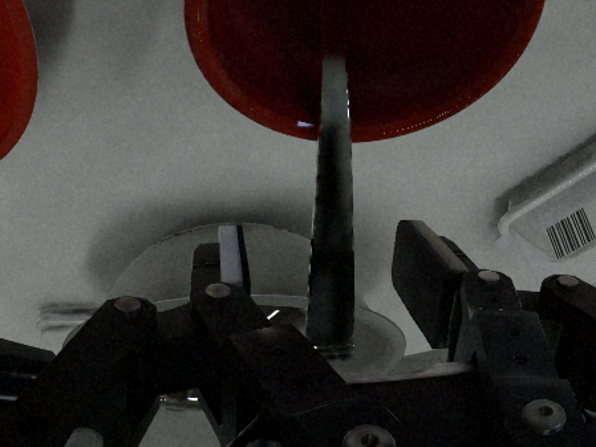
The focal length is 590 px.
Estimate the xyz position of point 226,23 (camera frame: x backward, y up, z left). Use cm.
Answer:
(-15.3, 5.5, 1.9)

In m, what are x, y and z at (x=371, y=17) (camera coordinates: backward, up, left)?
(-0.192, 0.069, -0.026)

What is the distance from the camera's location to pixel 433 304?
14.5 cm

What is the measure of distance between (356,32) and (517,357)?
13.0 centimetres

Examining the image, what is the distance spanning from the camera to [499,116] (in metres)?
0.292

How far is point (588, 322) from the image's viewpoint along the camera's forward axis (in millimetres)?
116

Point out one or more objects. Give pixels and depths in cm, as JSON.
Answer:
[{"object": "plastic container", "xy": [560, 173], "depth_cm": 32.8}]

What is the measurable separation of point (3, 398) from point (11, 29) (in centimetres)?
99.1

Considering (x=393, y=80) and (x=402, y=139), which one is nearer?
(x=393, y=80)

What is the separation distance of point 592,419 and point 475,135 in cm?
23.3

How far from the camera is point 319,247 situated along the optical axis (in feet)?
0.548

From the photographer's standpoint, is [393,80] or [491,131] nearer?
[393,80]

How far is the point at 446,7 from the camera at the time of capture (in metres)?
0.172

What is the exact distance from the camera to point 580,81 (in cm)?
27.7

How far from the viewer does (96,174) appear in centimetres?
30.0

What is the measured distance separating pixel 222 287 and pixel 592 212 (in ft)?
0.855

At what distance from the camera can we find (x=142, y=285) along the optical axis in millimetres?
292
